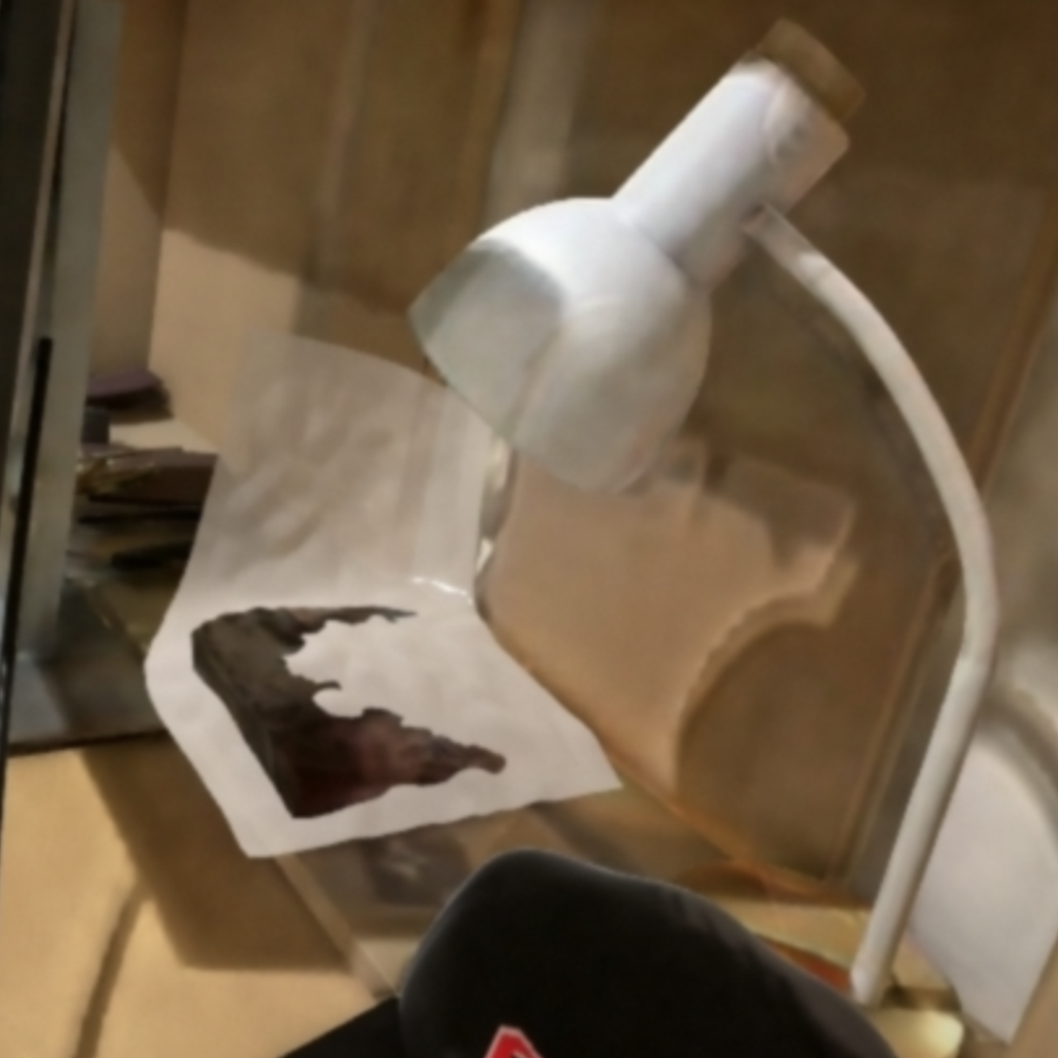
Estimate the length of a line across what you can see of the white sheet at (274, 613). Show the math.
Physical size: about 23.8 cm
Endpoints: (145, 660), (476, 540)
Size in pixels = sqrt((476 - 145)^2 + (660 - 540)^2) = 352 px
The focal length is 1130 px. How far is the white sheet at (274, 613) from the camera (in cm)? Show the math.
Depth = focal length * physical size / size in pixels = 1130 * 23.8 / 352 = 76.4 cm
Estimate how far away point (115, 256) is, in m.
1.25
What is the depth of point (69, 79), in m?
0.57
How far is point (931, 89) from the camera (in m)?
0.48
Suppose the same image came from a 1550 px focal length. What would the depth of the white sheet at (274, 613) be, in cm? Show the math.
Depth = focal length * physical size / size in pixels = 1550 * 23.8 / 352 = 104.8 cm
